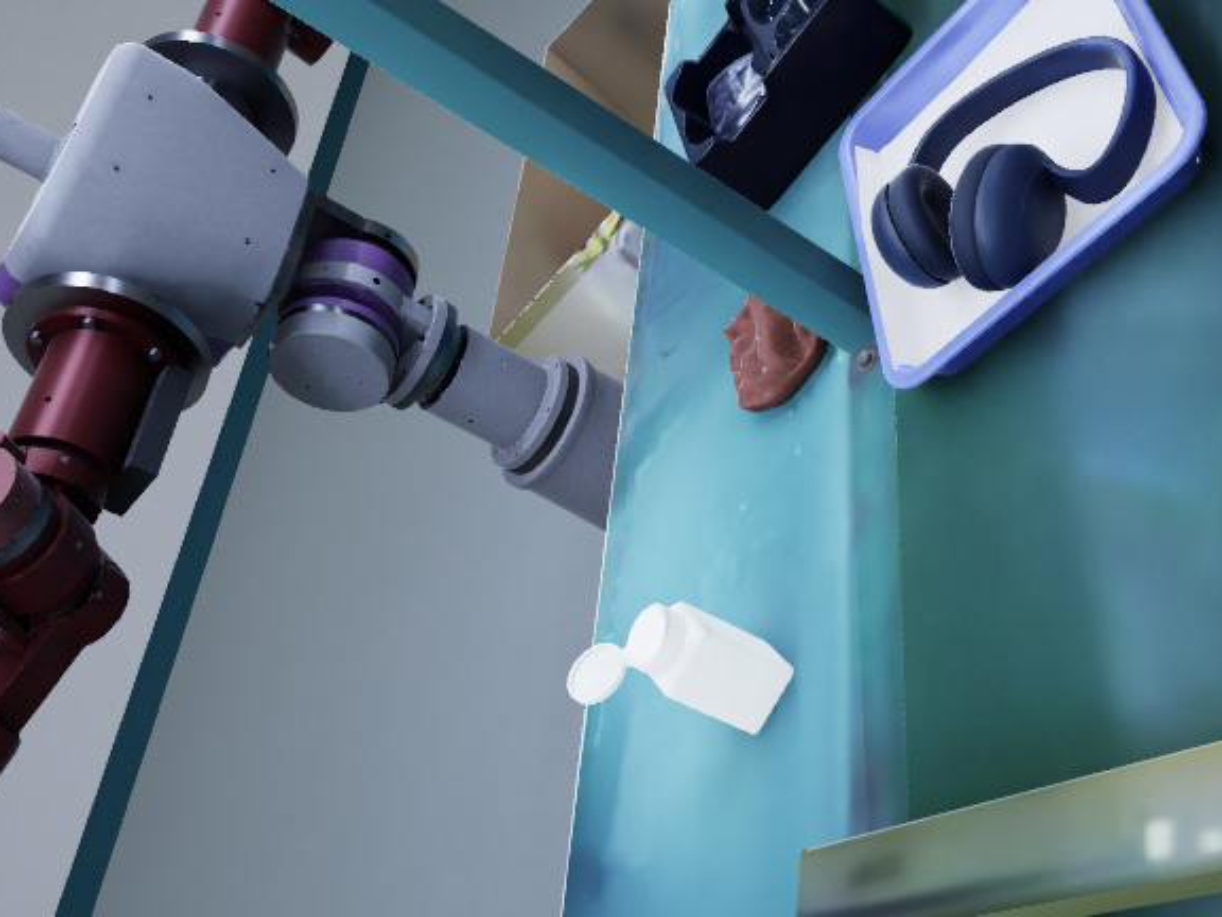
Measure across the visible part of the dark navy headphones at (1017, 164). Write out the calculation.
Physical span ≈ 20.0 cm
Edge pixels: (899, 275), (1136, 54)
Apparent span = √((1136 − 899)² + (275 − 54)²) = 324 px
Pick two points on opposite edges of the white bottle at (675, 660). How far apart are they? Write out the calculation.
Physical span ≈ 13.3 cm
Edge pixels: (594, 646), (788, 680)
Apparent span = √((788 − 594)² + (680 − 646)²) = 197 px
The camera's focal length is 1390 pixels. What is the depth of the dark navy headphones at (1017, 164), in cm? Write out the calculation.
Distance = focal length × physical span ÷ apparent span = 1390 × 20.0 ÷ 324 = 85.8 cm
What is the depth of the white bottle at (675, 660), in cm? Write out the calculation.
Distance = focal length × physical span ÷ apparent span = 1390 × 13.3 ÷ 197 = 93.8 cm
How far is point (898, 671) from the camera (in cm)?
85.2
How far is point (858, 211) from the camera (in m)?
1.059
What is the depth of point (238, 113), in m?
1.353
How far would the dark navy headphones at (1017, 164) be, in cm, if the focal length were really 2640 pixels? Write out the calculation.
Distance = focal length × physical span ÷ apparent span = 2640 × 20.0 ÷ 324 = 163.0 cm
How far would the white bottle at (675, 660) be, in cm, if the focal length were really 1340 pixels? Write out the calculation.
Distance = focal length × physical span ÷ apparent span = 1340 × 13.3 ÷ 197 = 90.5 cm
